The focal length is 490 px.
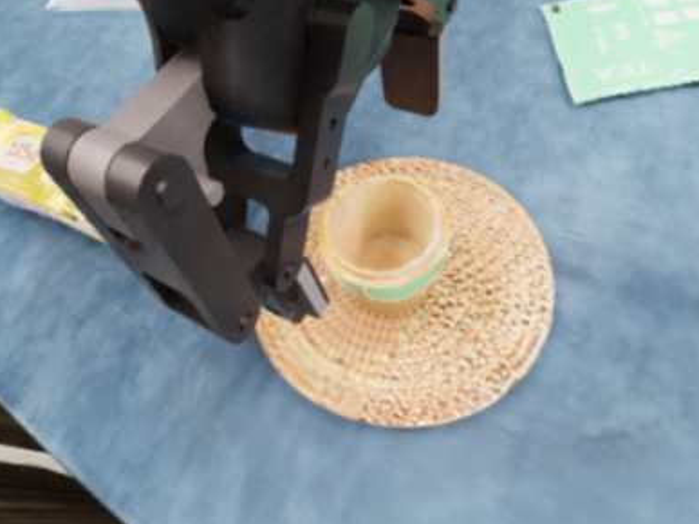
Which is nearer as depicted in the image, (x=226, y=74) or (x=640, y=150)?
(x=226, y=74)

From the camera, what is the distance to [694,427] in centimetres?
22.4

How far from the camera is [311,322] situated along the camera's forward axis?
0.261 m

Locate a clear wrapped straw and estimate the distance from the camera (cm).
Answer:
(112, 2), 41.9 cm

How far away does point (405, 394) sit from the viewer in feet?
0.780

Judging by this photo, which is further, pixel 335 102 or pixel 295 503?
pixel 295 503

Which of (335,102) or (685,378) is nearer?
(335,102)

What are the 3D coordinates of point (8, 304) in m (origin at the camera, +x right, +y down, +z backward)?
(-0.227, 0.029, -0.301)

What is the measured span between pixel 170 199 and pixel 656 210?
264 millimetres

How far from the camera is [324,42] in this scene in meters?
0.094

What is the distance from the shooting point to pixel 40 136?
0.295 metres

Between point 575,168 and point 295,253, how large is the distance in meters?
0.214

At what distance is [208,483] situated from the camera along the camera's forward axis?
237 millimetres

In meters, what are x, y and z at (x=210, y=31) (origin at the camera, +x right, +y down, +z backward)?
(-0.023, -0.037, -0.076)

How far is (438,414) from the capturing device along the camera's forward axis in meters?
0.232

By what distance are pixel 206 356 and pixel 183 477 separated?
61mm

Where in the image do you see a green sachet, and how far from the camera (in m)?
(678,37), 0.306 m

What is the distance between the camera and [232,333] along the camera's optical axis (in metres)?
0.111

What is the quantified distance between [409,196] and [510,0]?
0.203 metres
